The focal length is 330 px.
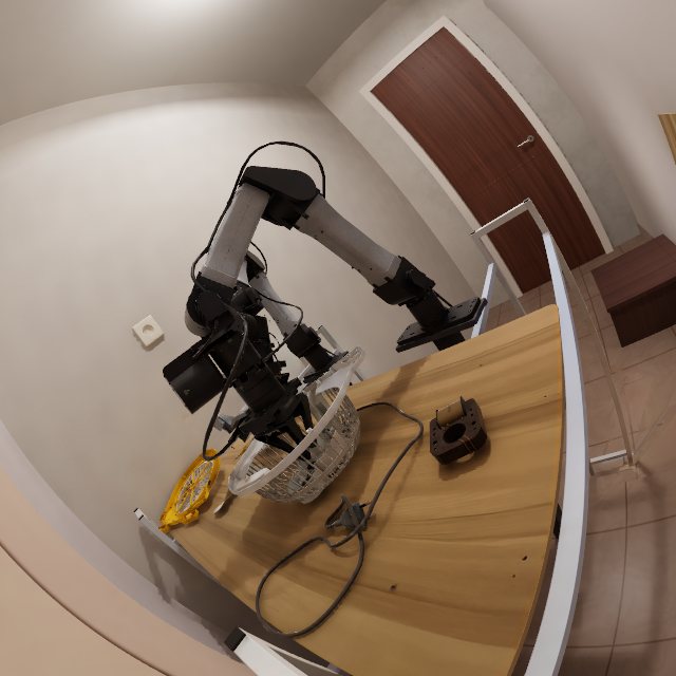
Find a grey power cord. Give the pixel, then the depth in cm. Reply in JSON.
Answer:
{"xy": [351, 519], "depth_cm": 31.7}

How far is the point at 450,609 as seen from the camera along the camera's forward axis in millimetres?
169

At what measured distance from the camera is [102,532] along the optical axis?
25.37 inches

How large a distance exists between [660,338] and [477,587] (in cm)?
169.4

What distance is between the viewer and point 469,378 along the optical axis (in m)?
0.42

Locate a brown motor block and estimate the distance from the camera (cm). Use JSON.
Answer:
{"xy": [446, 430], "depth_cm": 32.4}

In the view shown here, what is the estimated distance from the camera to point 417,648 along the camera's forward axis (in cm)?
15.4

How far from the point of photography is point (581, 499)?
17.6cm

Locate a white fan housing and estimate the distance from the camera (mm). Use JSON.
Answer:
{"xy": [333, 454], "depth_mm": 456}

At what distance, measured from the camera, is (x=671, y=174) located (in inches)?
28.30

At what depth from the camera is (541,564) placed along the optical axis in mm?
154

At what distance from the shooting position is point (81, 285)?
842mm

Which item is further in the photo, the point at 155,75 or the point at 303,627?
the point at 155,75

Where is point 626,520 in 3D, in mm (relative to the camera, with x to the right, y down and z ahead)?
(933, 589, 660)

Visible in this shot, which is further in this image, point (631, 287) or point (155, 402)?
point (631, 287)

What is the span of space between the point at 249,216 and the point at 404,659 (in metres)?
0.55

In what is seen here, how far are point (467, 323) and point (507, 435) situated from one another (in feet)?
1.01

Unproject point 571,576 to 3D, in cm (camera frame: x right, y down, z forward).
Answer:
(14.9, 15.2, 13.4)

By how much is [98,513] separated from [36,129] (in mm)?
1533

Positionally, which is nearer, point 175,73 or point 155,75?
point 155,75
